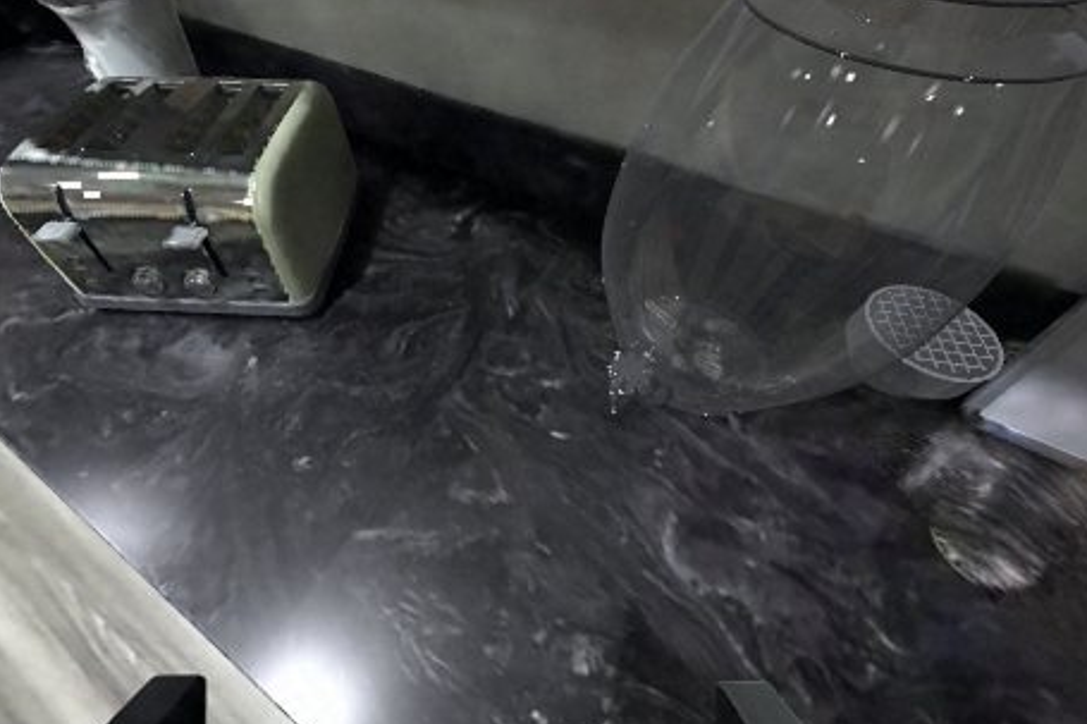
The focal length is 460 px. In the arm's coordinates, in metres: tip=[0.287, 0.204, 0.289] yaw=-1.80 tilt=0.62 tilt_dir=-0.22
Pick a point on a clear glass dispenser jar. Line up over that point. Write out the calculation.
Clear glass dispenser jar: pixel (820, 156)
Spot straight below the gripper: (485, 675)
Offset right in the image ≈ 0.162 m
Offset up in the image ≈ 0.199 m
Image right, in the arm's axes = (cos(yaw), sin(yaw)) = (cos(-1.80), sin(-1.80)) = (-0.227, -0.974)
Image up, in the arm's axes = (-sin(yaw), cos(yaw)) = (0.974, -0.227)
Move = offset right × image right + offset up × image up = 0.162 × (-0.227, -0.974) + 0.199 × (0.974, -0.227) = (0.157, -0.203) m
New position = tip + move = (0.287, 0.204) + (0.157, -0.203) = (0.444, 0.001) m
Distance to move = √(0.157² + (-0.203)²) = 0.257 m
Lined up already (within 0.02 m)? 0.257 ≥ 0.02, so no
